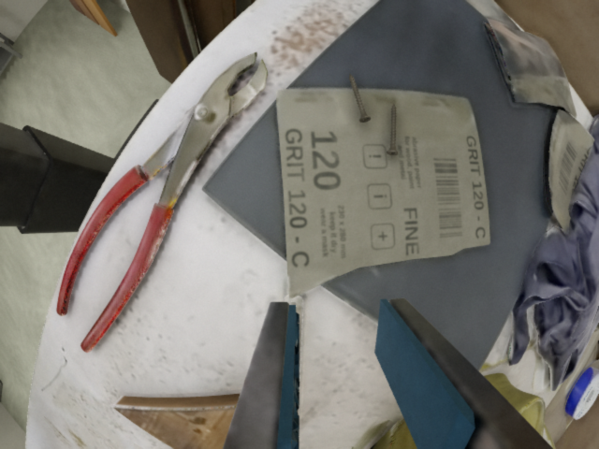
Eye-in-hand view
- how far away is the loose screw at 392,142 from the camera in this shot
- About 16.3 centimeters
- I'd like the distance from the camera to the worn sandpaper at 528,58.
- About 16.0 centimeters
- How far is the red handled pliers at 211,117 away from the surface at 356,236?
- About 11.8 centimeters
- Could you estimate how far the red handled pliers at 211,117 is from the camera?
- About 16.0 centimeters
- From where this photo was taken, how far away is the surface at 356,236?
- About 16.7 centimeters
- Can you tell if the surface at 365,369 is more than 31 centimeters away from the camera? True or false?
- False
- Check: the surface at 308,126 nearer than 8.2 centimeters to camera? True or false?
- False
